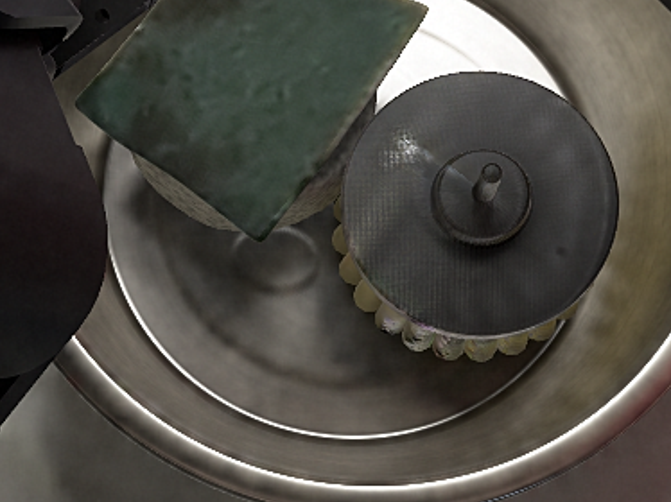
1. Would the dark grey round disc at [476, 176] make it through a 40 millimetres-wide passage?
No
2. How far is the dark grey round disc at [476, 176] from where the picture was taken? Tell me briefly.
922 millimetres from the camera.
